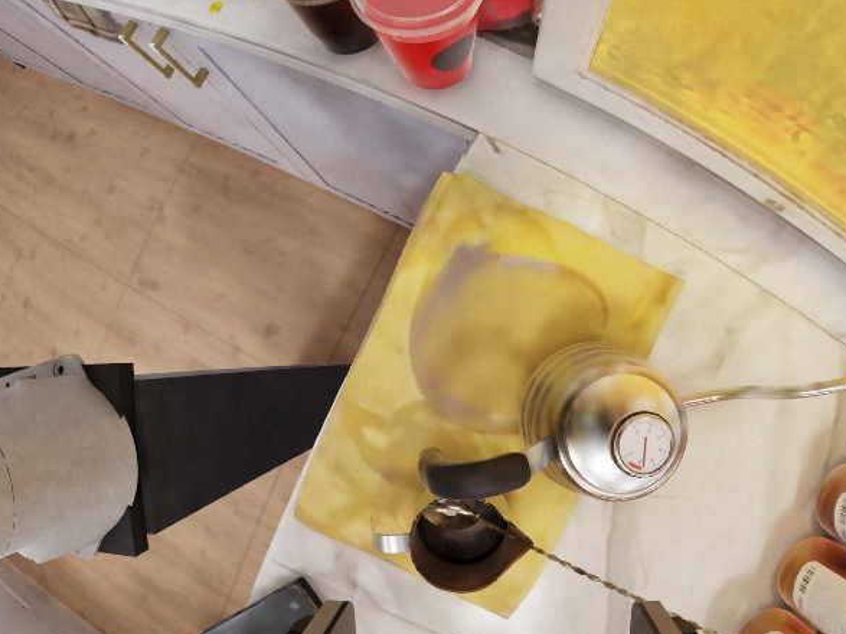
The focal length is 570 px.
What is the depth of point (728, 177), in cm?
41.1
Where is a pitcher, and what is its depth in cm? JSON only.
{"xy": [496, 552], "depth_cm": 42.8}
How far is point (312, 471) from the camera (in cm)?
43.6
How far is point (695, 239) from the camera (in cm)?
43.3
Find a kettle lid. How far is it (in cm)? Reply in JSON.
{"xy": [631, 428], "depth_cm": 28.9}
